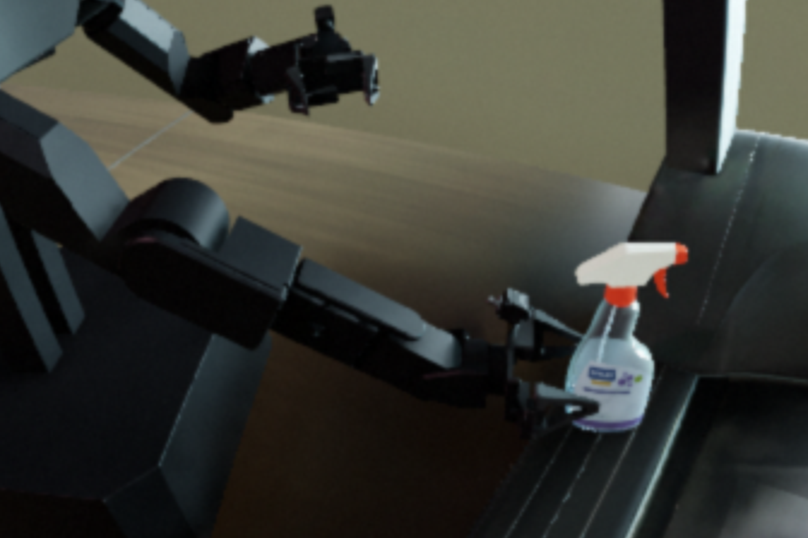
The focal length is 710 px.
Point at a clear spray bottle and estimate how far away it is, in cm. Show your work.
Location: (607, 347)
Edges: (572, 358), (651, 371)
Apparent size = sqrt((651 - 572)^2 + (371 - 358)^2) = 80 px
Real size ≈ 8.7 cm
Depth = focal length * real size / apparent size = 710 * 8.7 / 80 = 77.2 cm
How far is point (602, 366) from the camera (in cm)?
75.4
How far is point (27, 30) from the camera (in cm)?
69.9
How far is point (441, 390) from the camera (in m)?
0.768
